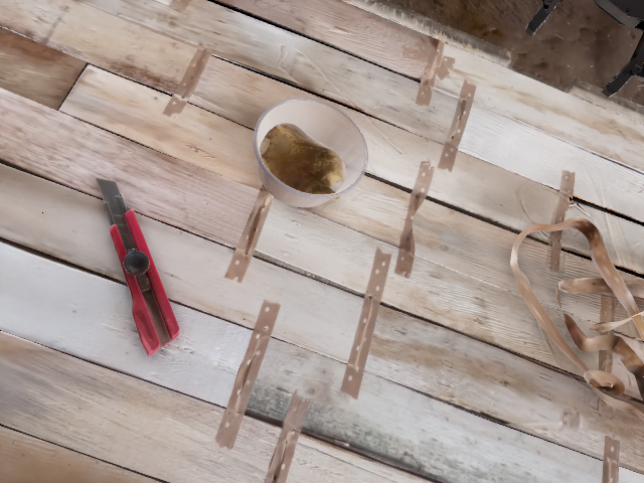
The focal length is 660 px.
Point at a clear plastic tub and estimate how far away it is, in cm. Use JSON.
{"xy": [344, 138], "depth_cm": 71.0}
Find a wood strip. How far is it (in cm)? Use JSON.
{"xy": [151, 180], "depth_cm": 67.3}
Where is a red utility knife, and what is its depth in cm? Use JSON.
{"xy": [158, 328], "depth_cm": 60.5}
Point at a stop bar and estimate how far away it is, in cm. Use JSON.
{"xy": [450, 32], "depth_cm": 83.8}
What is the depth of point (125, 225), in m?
0.638
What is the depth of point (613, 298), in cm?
75.5
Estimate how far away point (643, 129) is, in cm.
87.2
